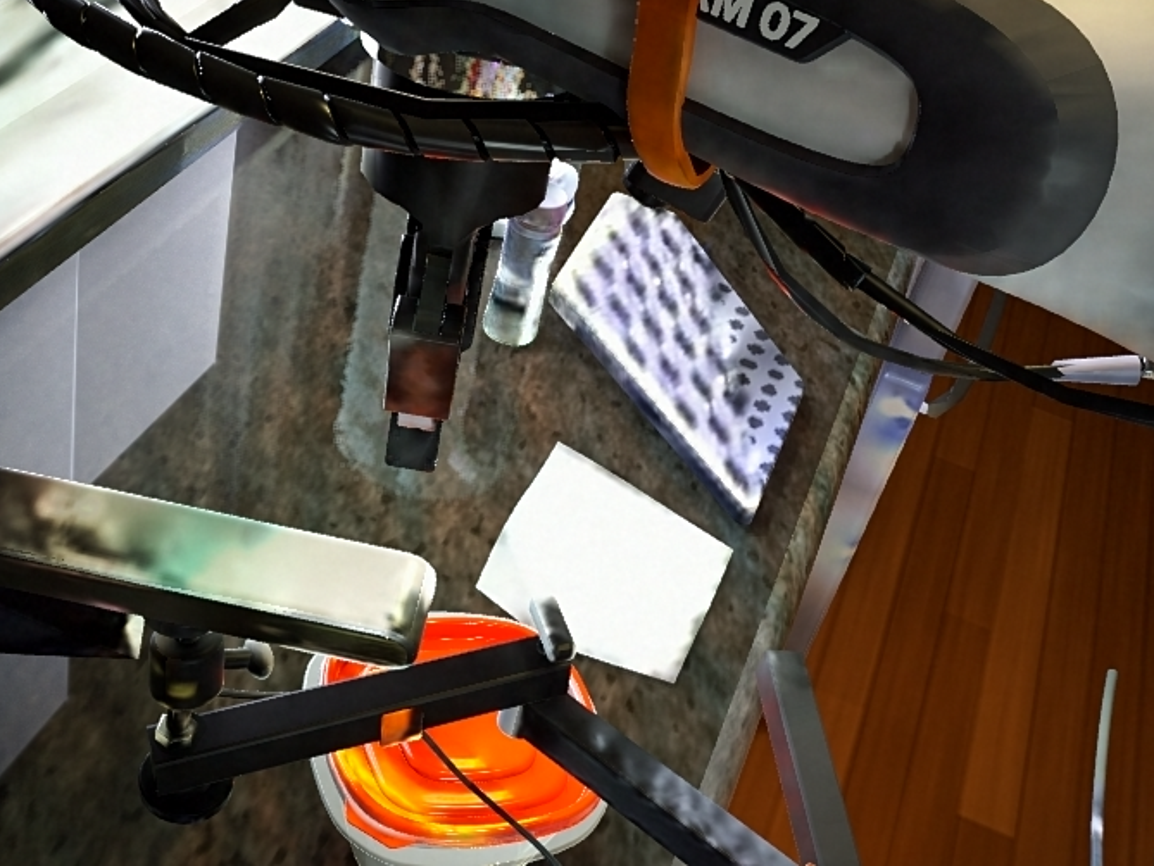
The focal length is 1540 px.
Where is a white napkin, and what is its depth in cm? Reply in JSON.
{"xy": [618, 535], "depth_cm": 114.3}
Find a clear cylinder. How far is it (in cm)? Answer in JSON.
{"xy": [514, 306], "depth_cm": 128.0}
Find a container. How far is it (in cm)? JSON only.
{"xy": [497, 856], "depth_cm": 80.4}
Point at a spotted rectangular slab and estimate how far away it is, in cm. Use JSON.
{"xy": [637, 307], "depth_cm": 135.0}
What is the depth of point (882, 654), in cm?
242.4
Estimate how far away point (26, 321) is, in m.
1.198
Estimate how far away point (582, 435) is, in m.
1.231
